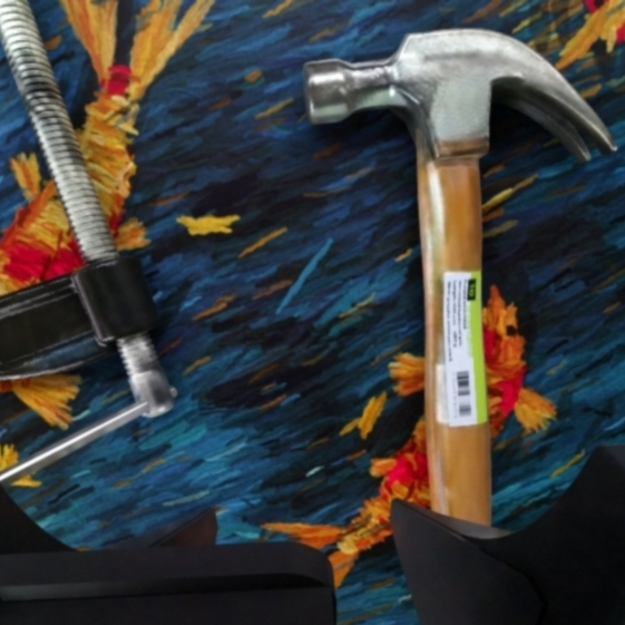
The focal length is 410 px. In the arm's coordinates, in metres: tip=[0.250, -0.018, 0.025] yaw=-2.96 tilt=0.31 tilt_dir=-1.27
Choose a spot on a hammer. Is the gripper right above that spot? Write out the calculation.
Hammer: at (458, 70)
Where the gripper would land: (305, 427)
Error right in the image: about 0.071 m
Error up in the image: about 0.171 m
Image right, in the arm's axes = (cos(yaw), sin(yaw)) = (cos(-2.96), sin(-2.96)) = (-0.984, -0.181)
Image up, in the arm's axes = (-sin(yaw), cos(yaw)) = (0.181, -0.984)
Move = error right * image right + error up * image up = 0.071 * (-0.984, -0.181) + 0.171 * (0.181, -0.984) = (-0.039, -0.181) m
New position = tip + move = (0.250, -0.018) + (-0.039, -0.181) = (0.211, -0.199) m
Length of the move = sqrt((-0.039)^2 + (-0.181)^2) = 0.185 m
Lined up (within 0.02 m)? 0.185 >= 0.02, so no
